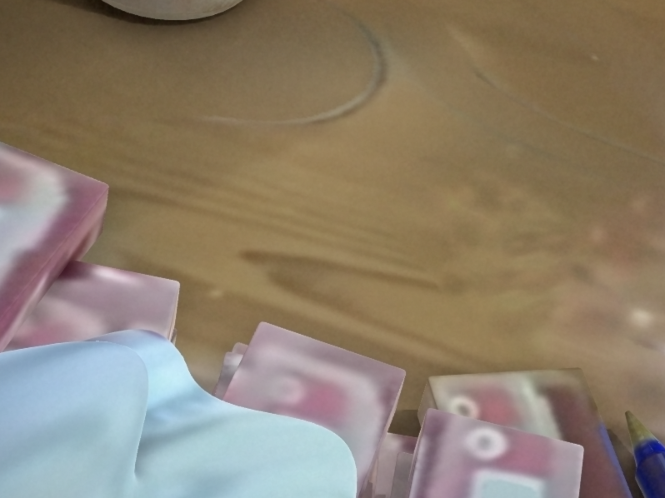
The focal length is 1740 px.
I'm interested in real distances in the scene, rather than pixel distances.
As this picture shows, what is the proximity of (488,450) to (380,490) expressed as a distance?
0.086ft

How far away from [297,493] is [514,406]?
0.347ft

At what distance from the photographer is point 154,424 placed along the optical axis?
0.712 ft

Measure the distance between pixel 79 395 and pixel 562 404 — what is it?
130mm

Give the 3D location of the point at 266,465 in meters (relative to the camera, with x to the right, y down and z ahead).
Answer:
(-0.008, 0.026, 0.210)

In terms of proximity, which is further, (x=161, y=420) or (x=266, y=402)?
(x=266, y=402)

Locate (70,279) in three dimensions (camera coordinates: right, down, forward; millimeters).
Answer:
(-41, 5, 273)

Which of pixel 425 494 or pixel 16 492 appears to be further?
pixel 425 494

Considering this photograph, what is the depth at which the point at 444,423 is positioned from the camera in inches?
10.49

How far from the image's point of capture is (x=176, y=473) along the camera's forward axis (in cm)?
21.1

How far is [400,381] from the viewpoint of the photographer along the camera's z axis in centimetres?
27.8

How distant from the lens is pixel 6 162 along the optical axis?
28.1 cm

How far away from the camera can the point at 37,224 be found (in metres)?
0.27

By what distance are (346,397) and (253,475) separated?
66 mm

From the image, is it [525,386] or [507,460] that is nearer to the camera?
[507,460]

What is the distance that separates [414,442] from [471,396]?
0.057 feet

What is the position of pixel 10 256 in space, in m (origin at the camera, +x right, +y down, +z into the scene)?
(-0.049, 0.001, 0.265)

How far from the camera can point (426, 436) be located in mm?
264

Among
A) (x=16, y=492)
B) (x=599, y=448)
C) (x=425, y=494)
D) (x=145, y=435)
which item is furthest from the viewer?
(x=599, y=448)

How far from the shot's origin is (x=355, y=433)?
0.882 ft

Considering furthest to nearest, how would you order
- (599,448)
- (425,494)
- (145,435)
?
1. (599,448)
2. (425,494)
3. (145,435)

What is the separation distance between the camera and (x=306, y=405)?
0.27 m
